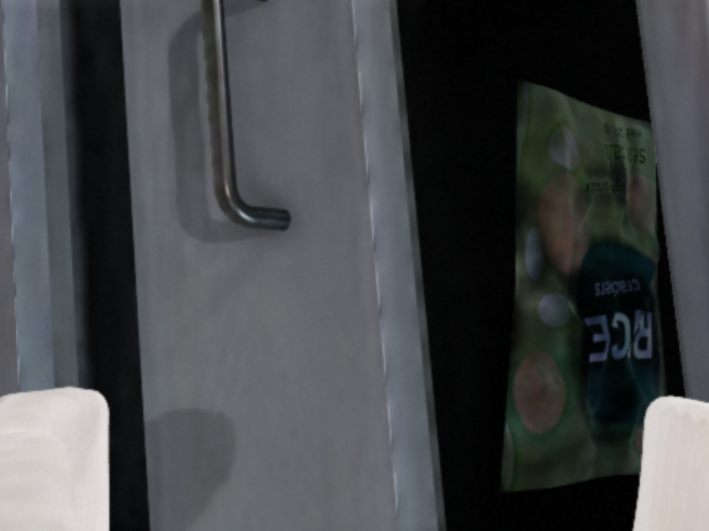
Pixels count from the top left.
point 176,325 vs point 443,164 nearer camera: point 176,325
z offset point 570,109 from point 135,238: 15 centimetres
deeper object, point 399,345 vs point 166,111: point 166,111
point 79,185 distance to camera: 66 centimetres
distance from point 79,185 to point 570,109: 30 centimetres
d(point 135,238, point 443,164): 17 centimetres
